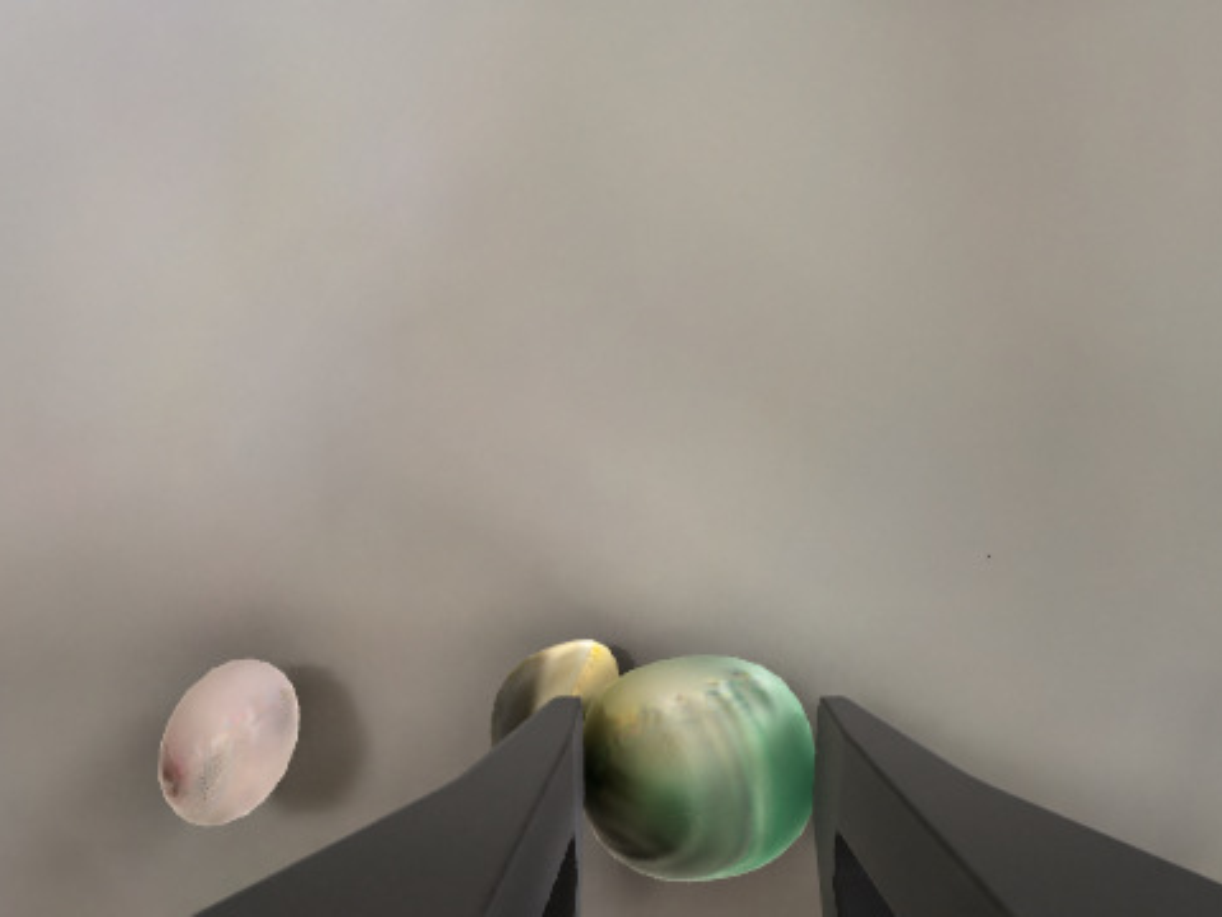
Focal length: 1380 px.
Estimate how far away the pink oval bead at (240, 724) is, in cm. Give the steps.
Physical span ~ 1.7 cm
Edges: (180, 814), (277, 669)
Span in the image = sqrt((277 - 180)**2 + (814 - 669)**2) = 174 px
Distance = focal length * physical span / span in the image = 1380 * 1.7 / 174 = 13.5 cm
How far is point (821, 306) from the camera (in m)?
0.138
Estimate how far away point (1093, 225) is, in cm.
13.2
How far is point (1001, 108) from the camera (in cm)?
13.1
